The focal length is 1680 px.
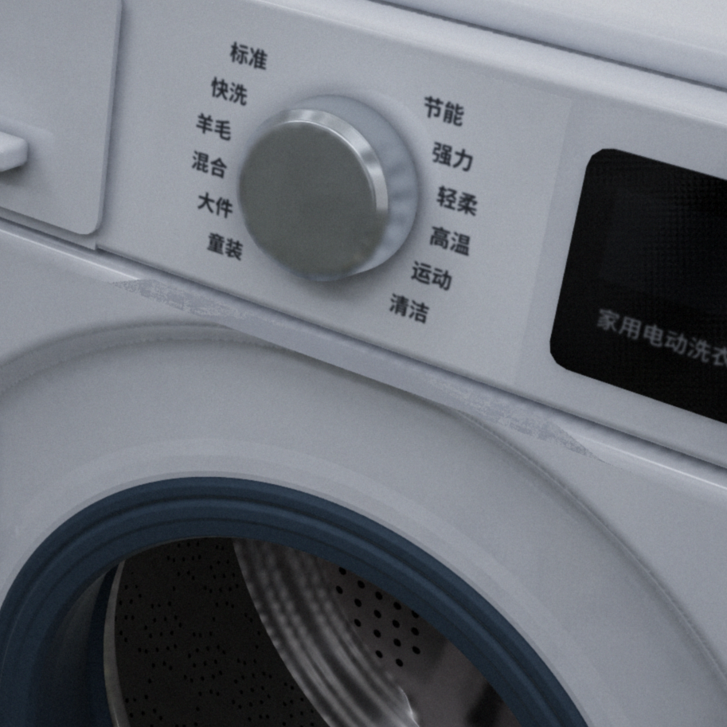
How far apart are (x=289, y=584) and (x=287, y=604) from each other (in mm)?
14

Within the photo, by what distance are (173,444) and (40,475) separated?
78mm

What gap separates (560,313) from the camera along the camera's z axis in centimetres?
57.6

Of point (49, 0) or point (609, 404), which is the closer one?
point (609, 404)

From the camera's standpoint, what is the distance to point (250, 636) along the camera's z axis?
3.802ft

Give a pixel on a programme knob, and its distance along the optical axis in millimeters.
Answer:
(345, 190), 574 millimeters

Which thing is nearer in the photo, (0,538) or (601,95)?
(601,95)

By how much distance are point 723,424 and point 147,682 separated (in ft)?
1.948

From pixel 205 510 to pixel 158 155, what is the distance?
155 millimetres

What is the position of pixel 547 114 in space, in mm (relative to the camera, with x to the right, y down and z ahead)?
(61, -83, 558)

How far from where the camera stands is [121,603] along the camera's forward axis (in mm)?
1056

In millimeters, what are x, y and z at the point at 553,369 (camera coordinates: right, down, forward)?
(66, 2, 586)

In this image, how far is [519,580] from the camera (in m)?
0.641

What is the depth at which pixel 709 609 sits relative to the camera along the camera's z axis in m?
0.587

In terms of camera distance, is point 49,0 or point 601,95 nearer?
point 601,95

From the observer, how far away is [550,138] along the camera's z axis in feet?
1.837

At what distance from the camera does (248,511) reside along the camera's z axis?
0.690 m

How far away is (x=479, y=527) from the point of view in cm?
64.3
